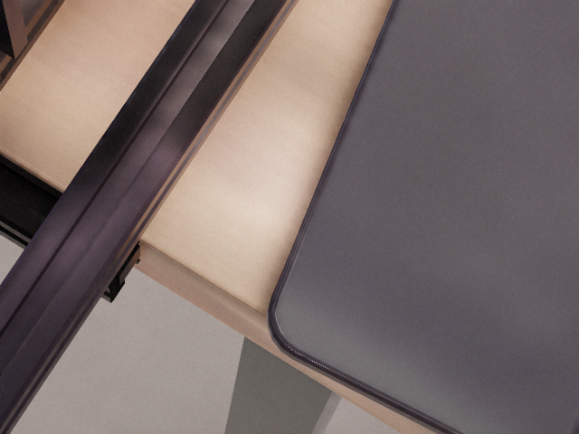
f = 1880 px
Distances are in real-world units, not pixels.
How far is pixel 446,61 to pixel 16,413?
0.145 m

Looking at this photo, what's the depth of pixel 16,413?
0.470 m

what is distance between pixel 543,213 and pixel 45,31
0.141 m

Is pixel 134,258 less than 0.24 m away from where the picture was taken?
No

Estimate the real-world distance between pixel 134,258 and pixel 505,366.
0.102 m

Would you say pixel 45,31 sits under 1 m away from the camera?
Yes

